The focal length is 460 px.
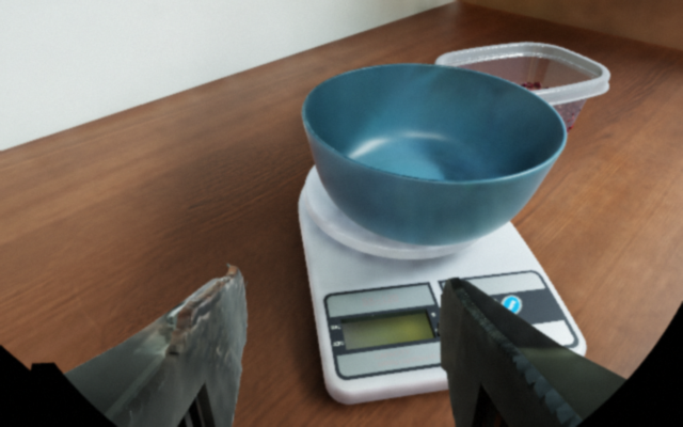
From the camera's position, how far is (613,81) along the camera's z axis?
621 mm

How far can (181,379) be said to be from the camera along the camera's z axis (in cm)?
6.8

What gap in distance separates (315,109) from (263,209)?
0.10 metres

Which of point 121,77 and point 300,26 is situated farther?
point 300,26

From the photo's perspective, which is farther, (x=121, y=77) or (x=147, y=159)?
(x=121, y=77)

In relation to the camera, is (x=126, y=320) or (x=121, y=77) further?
(x=121, y=77)

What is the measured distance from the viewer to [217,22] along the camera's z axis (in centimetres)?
56.1

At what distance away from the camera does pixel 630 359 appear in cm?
27.9

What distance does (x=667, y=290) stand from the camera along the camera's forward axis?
0.32 meters

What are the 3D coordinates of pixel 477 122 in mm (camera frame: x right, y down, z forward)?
(107, -72, 367)

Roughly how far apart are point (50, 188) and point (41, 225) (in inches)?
2.08

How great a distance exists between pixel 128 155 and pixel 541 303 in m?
0.38

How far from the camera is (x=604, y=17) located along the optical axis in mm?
780

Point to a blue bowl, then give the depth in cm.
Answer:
(448,151), 38.1 cm

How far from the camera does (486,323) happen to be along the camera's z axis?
79 mm

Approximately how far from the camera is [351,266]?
0.30m

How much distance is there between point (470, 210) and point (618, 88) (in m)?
0.48

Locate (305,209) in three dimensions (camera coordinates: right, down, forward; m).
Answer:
(-0.027, -0.003, 0.349)
